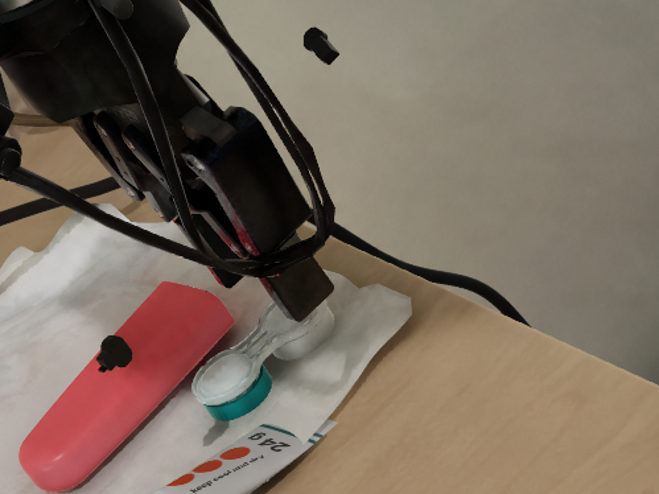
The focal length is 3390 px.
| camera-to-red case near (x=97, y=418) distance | 1.38 m. |
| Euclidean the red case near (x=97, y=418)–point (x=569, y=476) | 0.24 m. |
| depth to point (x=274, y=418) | 1.35 m. |
